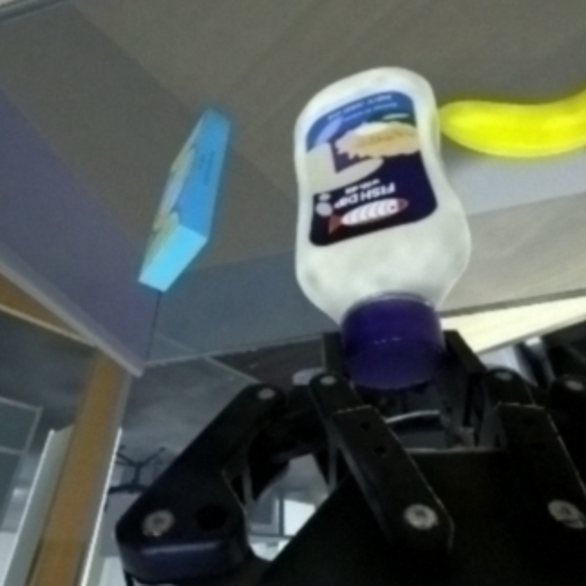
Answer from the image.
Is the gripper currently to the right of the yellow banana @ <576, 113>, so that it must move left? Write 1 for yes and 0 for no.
0
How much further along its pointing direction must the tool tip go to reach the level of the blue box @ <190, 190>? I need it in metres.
0.134
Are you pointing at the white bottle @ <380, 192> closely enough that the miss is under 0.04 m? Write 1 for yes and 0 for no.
0
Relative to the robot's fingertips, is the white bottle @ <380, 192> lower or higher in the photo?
higher
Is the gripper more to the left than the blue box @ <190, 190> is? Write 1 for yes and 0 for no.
0
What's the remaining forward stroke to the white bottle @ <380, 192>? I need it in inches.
1.4
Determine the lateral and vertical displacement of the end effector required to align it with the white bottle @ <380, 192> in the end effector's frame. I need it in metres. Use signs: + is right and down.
(-0.001, -0.059)
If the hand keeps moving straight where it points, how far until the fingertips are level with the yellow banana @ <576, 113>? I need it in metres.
0.186
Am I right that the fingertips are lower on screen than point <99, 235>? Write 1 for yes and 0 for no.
1
